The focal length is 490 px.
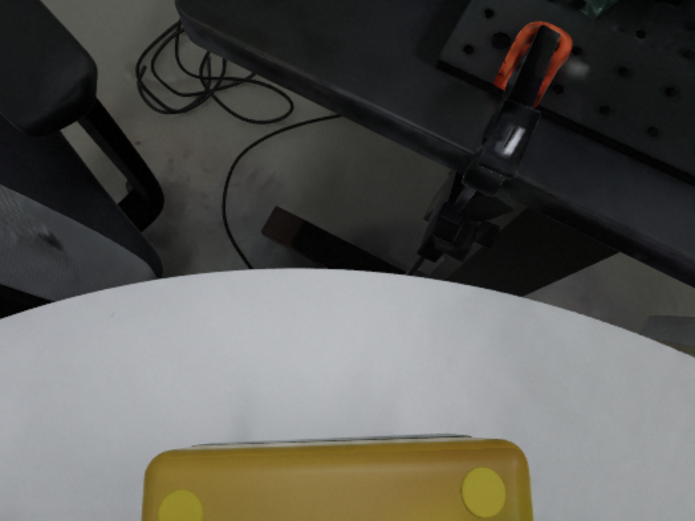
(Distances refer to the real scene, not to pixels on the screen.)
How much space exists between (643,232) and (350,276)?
0.147 meters

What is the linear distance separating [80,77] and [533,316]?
39.6 cm

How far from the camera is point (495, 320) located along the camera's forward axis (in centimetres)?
25.9

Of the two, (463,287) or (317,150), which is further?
(317,150)

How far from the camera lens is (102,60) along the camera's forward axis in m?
1.111

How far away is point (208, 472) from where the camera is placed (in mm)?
88

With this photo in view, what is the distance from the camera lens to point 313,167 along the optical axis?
3.520ft

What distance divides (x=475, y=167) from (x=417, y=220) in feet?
2.726

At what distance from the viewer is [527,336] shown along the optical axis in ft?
0.845

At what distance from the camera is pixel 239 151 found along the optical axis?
42.25 inches

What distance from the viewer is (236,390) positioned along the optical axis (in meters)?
0.243

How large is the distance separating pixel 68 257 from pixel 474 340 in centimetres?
28.6

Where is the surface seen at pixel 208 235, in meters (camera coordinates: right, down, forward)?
(-0.296, -0.054, 1.024)

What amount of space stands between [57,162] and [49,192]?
3.8 centimetres

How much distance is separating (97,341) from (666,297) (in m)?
1.101

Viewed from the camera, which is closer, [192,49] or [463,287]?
[463,287]

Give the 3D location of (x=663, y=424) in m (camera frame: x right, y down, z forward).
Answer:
(0.150, 0.078, 0.251)

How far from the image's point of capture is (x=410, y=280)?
0.261 meters

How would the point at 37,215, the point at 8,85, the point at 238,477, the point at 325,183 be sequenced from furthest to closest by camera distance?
the point at 325,183, the point at 8,85, the point at 37,215, the point at 238,477

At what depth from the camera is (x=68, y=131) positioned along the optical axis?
1064 millimetres

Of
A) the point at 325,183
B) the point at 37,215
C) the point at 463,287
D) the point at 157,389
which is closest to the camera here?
the point at 157,389

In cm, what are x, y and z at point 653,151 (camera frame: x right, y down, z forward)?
(15.2, -5.5, 26.3)

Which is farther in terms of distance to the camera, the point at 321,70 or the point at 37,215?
the point at 37,215
